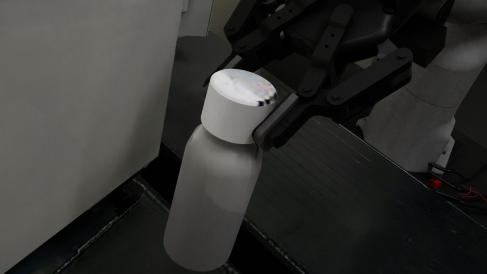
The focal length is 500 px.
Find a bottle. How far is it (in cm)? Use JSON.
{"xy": [224, 159], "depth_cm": 32.1}
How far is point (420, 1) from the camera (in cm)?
34.1
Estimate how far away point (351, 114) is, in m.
0.320
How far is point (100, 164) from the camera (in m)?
0.411
